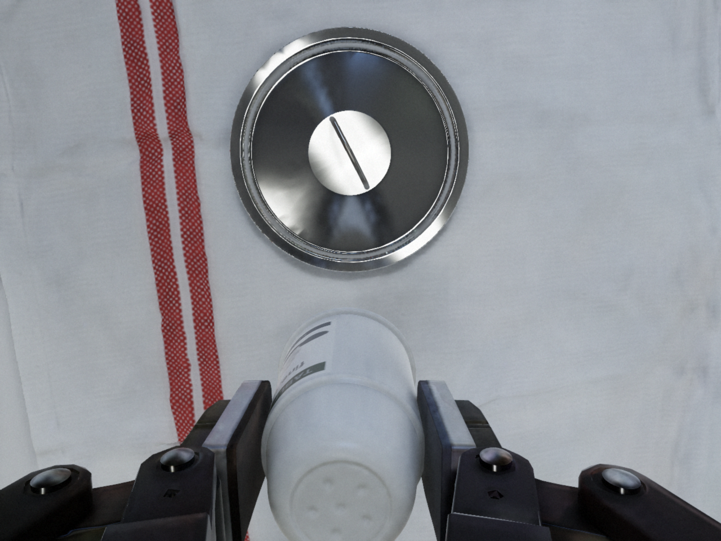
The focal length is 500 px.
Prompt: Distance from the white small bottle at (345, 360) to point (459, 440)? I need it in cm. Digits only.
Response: 4

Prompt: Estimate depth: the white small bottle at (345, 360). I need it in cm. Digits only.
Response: 12

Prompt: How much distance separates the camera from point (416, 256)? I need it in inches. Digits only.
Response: 9

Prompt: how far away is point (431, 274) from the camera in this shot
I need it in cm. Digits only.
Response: 22

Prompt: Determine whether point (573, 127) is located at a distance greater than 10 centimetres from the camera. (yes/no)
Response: Yes

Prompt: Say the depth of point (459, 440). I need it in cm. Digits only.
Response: 9

